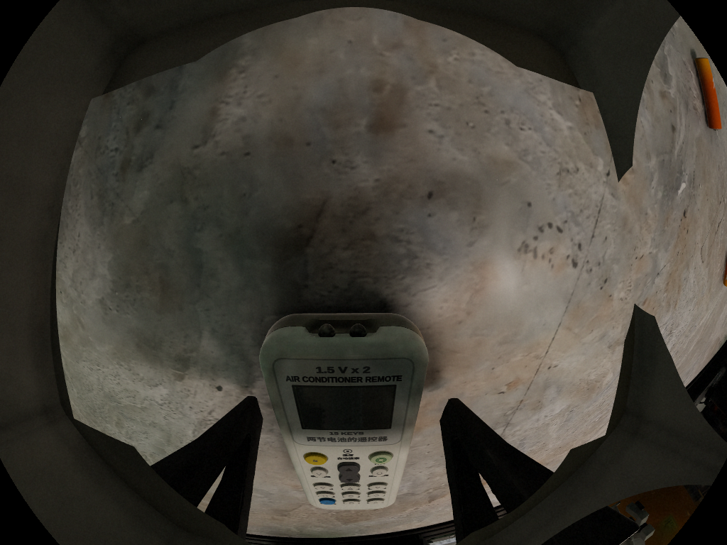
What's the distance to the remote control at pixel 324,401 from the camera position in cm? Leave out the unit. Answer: 7.8
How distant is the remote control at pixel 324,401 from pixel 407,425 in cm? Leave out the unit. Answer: 3.1
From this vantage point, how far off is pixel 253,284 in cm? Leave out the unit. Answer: 8.7
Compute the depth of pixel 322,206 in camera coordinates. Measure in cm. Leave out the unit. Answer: 7.8
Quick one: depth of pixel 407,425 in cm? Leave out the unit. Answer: 8.5
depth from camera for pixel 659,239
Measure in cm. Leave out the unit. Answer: 8.4
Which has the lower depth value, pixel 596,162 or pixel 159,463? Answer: pixel 159,463
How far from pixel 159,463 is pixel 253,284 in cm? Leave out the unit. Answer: 6.2
